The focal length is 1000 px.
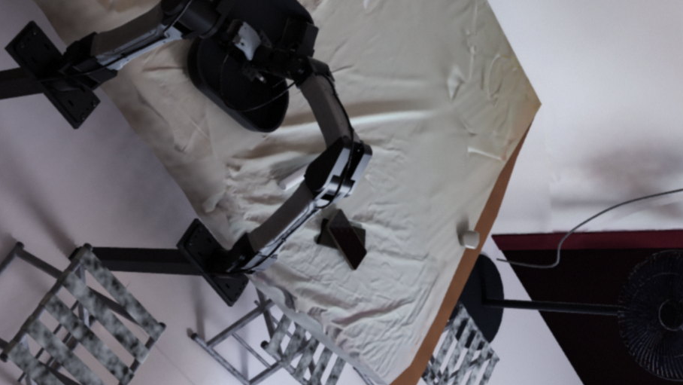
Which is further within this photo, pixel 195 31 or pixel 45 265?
pixel 45 265

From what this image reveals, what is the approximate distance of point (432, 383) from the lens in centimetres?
324.1

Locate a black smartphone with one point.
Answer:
(338, 224)

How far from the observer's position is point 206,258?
2.210m

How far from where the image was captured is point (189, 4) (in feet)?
5.527

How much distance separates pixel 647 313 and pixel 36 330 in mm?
2107

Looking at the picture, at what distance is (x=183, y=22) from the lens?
1714 millimetres

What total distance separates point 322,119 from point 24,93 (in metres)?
0.603

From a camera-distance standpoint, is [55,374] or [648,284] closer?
[55,374]

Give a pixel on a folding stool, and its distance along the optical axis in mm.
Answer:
(303, 346), 3002 mm

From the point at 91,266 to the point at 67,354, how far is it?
20.2 centimetres

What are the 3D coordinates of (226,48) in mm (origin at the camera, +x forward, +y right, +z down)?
(2240, -258, -321)

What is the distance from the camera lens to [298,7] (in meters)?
2.406

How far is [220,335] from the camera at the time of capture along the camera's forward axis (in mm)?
2898

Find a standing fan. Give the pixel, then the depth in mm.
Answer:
(672, 298), 3360 mm

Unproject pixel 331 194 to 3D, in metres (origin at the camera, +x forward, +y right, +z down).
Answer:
(2.051, -0.021, 0.003)

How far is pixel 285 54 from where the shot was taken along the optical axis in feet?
7.134

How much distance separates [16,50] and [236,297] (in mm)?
744

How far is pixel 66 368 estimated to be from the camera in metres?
2.214
